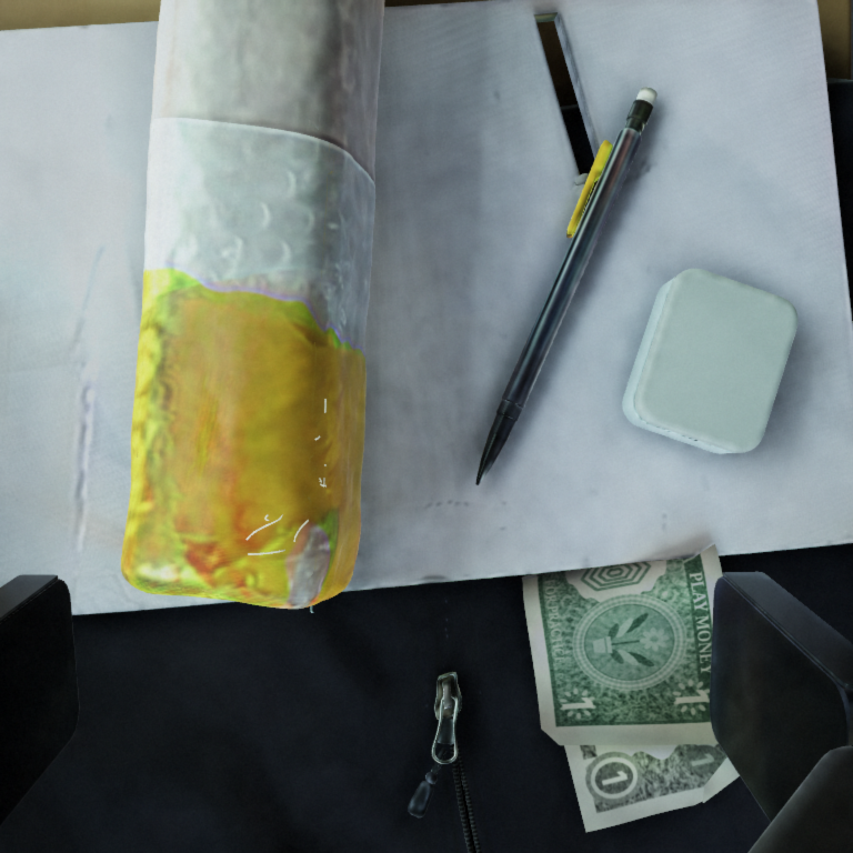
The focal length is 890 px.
### Compute the x-y correction (end-effector frame, no approach) needed to point the gripper at the long wrapped roll at (279, 170). Roughly is fine.
Left: 3 cm, up: 8 cm.

### Compute the x-y correction (end-effector frame, no approach) needed to point the gripper at the writing utensil at (593, 223). Roughly is fine.
Right: 6 cm, up: 7 cm.

### Compute the x-y correction (end-effector frame, no approach) needed to point the gripper at the small rounded box at (693, 384). Roughly is fine.
Right: 9 cm, up: 2 cm.

### Compute the x-y correction (end-effector frame, no approach) needed to point the gripper at the spot at pixel (431, 158). Roughly is fine.
Right: 1 cm, up: 9 cm.

### Compute the x-y correction (end-effector frame, no approach) needed to point the gripper at the spot at pixel (531, 280). Roughly is fine.
Right: 4 cm, up: 5 cm.

### Compute the x-y correction (end-effector frame, no approach) needed to point the gripper at the spot at pixel (54, 783). Roughly is fine.
Left: 12 cm, down: 11 cm.

